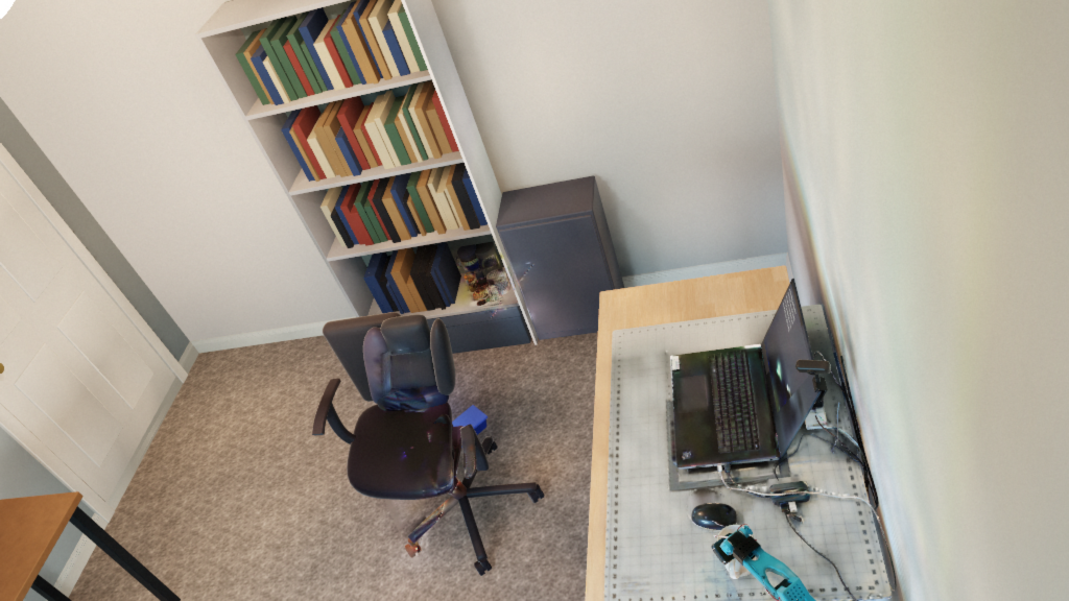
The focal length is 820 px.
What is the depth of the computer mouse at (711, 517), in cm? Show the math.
True size ≈ 10.9 cm
Endpoints: (691, 517), (736, 517)
Size in pixels = 736 - 691 = 45 px
Depth = focal length * true size / size in pixels = 820 * 10.9 / 45 = 198.6 cm
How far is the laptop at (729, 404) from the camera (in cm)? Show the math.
True size ≈ 43.6 cm
Endpoints: (675, 439), (812, 352)
Size in pixels = sqrt((812 - 675)^2 + (439 - 352)^2) = 162 px
Depth = focal length * true size / size in pixels = 820 * 43.6 / 162 = 220.7 cm
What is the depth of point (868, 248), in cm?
157.8
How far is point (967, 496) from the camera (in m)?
1.07
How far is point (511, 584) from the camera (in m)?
3.02
